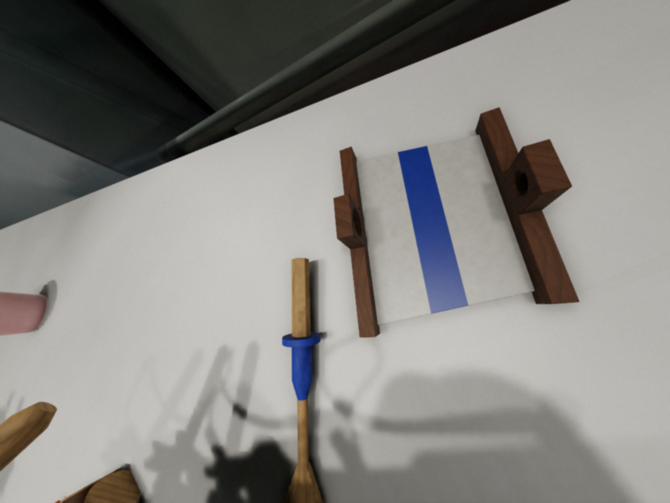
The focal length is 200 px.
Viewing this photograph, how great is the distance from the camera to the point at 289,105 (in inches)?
30.77

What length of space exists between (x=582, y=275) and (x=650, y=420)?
2.19 inches

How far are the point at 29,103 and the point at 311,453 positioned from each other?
0.729 meters

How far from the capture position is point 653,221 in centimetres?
8.9

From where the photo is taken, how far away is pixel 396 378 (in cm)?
11.1

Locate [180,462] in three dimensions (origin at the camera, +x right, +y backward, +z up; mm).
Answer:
(-113, -150, -154)

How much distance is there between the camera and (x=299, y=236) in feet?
0.517

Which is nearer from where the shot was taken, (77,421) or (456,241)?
(456,241)

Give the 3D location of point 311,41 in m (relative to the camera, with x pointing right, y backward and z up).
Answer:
(-0.069, -0.612, 0.627)

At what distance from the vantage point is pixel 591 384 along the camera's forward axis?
85 millimetres

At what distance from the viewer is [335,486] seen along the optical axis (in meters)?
0.110

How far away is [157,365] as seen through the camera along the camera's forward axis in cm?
18.3

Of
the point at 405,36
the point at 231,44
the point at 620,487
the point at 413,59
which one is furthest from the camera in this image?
the point at 413,59

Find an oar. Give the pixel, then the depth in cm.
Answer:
(301, 328), 12.1 cm

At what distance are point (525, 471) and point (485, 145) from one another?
0.510ft

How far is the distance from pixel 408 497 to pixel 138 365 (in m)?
0.239

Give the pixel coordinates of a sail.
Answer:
[404,245]

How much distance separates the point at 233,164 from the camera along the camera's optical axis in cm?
21.1

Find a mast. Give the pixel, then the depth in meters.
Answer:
(25, 432), 0.074 meters

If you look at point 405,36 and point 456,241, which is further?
point 405,36
